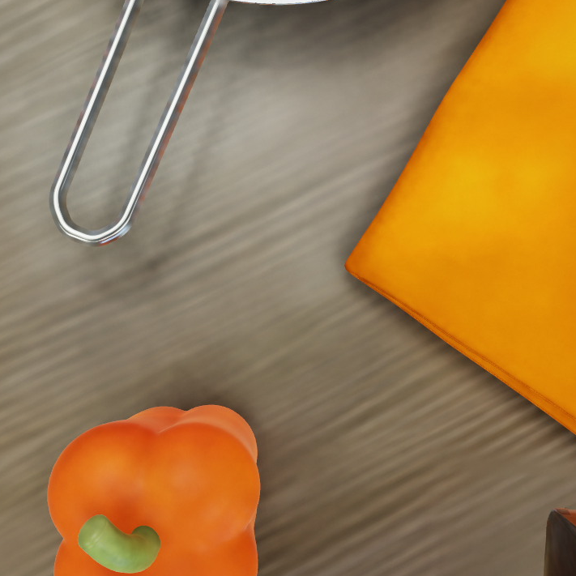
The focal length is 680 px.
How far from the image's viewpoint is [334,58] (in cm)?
19.5

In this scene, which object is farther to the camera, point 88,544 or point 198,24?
point 198,24

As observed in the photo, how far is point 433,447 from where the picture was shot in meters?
0.19

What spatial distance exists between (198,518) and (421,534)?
84 mm

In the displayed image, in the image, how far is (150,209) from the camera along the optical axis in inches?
7.65

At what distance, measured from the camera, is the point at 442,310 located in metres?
0.18

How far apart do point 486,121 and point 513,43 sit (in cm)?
2.2

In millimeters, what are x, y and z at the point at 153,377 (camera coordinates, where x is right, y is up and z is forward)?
(-39, -26, 193)

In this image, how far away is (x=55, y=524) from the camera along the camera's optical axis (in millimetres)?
140

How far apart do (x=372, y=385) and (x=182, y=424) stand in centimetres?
6.8

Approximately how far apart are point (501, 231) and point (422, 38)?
0.06 m

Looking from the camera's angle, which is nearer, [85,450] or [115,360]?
[85,450]

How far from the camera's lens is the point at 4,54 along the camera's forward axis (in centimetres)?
19.5

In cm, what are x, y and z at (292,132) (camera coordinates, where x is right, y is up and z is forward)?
(0.1, 4.5, 19.5)

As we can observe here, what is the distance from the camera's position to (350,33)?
195mm

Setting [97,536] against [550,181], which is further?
[550,181]

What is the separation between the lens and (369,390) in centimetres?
19.3
